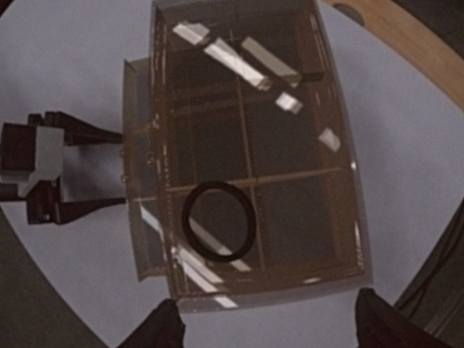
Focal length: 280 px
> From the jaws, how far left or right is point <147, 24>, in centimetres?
Just about 13.7 cm left.
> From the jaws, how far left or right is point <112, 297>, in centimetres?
Just about 16.4 cm left.
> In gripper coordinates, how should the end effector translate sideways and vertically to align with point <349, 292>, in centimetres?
Aligning the claw with point <349, 292> in the tool frame takes 9.3 cm right and 13.9 cm down.
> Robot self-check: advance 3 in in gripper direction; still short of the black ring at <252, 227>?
no
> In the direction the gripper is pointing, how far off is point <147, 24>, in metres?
0.287 m or so.
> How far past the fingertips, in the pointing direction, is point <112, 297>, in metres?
0.117 m forward.
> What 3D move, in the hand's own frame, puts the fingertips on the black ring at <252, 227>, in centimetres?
It's 0.5 cm left, 1.0 cm down and 6.5 cm forward.
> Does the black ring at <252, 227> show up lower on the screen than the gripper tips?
No.
